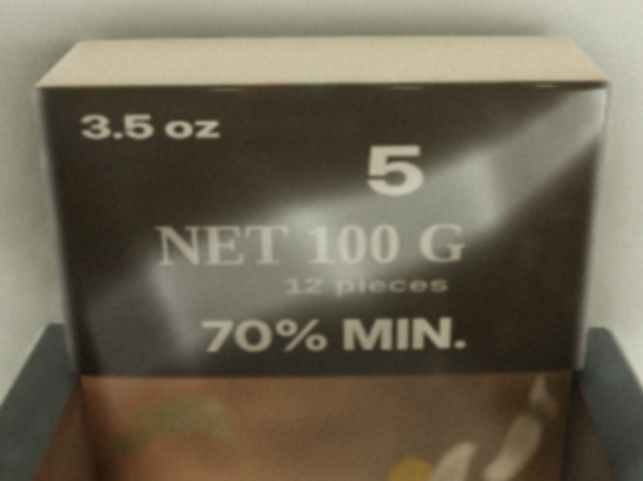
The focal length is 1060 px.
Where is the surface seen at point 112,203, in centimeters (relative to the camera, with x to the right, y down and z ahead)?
(-1.8, -0.3, 9.4)

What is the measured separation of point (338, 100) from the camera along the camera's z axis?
0.297ft

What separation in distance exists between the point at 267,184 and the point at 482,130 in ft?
0.06

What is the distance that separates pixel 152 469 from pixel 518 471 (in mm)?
36

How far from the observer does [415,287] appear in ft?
0.32

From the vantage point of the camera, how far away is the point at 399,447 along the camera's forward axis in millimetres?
102

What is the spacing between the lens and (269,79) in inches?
3.62

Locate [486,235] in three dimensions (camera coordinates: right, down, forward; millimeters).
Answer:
(15, 0, 94)

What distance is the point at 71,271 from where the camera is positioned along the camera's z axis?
96mm

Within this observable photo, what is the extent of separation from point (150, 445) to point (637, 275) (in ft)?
0.19

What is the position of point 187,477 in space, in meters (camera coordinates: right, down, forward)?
(-0.013, 0.023, 0.104)

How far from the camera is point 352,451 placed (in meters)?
0.10

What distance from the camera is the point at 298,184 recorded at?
0.304 ft

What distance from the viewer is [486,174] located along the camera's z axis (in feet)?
0.30

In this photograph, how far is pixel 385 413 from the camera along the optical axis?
0.331ft
